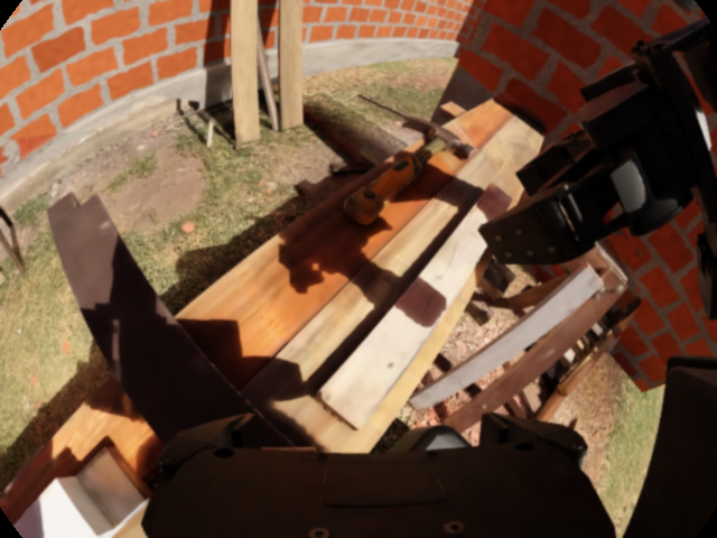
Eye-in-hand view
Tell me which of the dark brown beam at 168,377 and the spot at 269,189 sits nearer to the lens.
The dark brown beam at 168,377
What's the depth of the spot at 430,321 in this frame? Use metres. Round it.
0.29 metres
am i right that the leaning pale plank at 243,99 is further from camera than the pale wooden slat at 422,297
Yes
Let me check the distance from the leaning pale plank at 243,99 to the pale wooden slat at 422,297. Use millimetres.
1450 millimetres
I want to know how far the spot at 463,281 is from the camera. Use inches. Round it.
13 inches
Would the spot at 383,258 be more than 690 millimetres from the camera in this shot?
No
